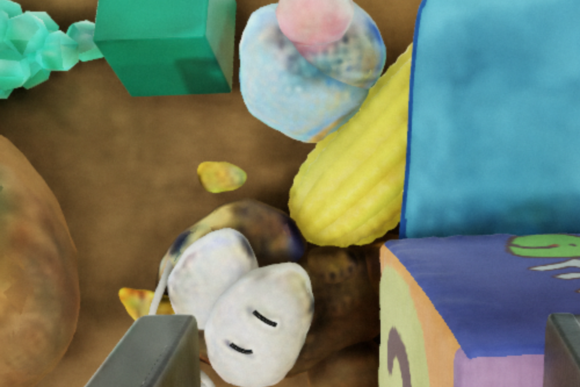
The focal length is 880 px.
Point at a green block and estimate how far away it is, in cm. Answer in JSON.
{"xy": [144, 20], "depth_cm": 22.1}
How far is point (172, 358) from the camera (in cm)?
9.2
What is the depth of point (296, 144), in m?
0.250
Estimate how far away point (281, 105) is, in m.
0.216
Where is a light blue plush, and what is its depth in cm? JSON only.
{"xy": [334, 55], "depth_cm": 21.1}
